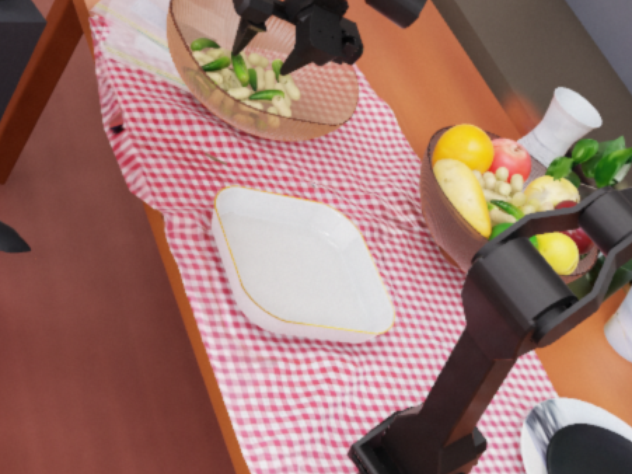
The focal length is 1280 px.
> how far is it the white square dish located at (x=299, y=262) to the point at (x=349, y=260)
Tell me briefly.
~0.07m
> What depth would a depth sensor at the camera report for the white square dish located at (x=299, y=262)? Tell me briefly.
1.47m or so.
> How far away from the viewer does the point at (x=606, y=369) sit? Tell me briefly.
Somewhere near 1.67m.
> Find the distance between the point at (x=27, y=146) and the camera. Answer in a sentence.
The point at (x=27, y=146) sits about 2.59m away.
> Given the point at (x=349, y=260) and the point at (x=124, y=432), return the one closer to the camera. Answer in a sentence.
The nearer one is the point at (x=349, y=260).
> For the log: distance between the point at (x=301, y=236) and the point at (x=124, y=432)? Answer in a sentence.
That's roughly 0.82m.
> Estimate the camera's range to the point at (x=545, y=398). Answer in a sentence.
The depth is 1.55m.
